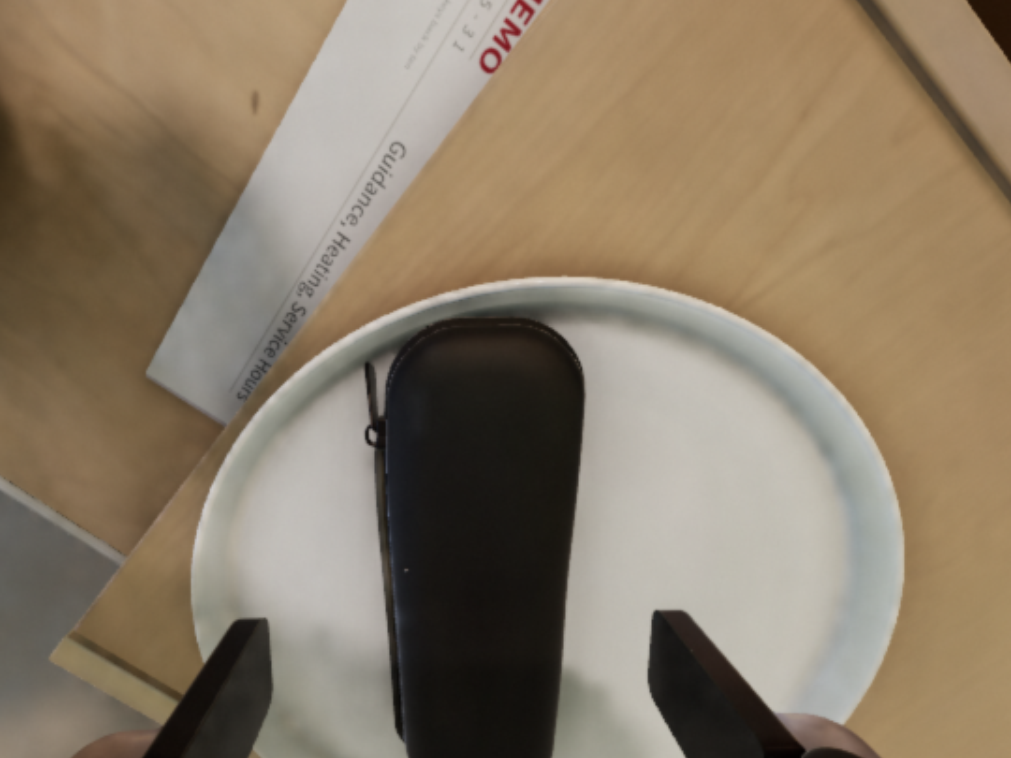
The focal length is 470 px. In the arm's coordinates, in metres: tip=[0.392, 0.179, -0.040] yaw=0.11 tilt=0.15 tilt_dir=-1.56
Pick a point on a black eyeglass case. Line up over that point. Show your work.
Black eyeglass case: pixel (468, 414)
Spot straight below the gripper: (460, 559)
Error right in the picture ≈ 0.002 m
Error up in the picture ≈ 0.046 m
Picture right, in the arm's axes = (cos(yaw), sin(yaw)) = (cos(0.11), sin(0.11)) = (0.994, 0.110)
Picture up, in the arm's axes = (-sin(yaw), cos(yaw)) = (-0.110, 0.994)
Move = error right × picture right + error up × picture up = 0.002 × (0.994, 0.110) + 0.046 × (-0.110, 0.994) = (-0.003, 0.046) m
New position = tip + move = (0.392, 0.179) + (-0.003, 0.046) = (0.389, 0.225) m
Length of the move = √((-0.003)² + 0.046²) = 0.046 m
Already lined up (within 0.02 m)? 0.046 ≥ 0.02, so no
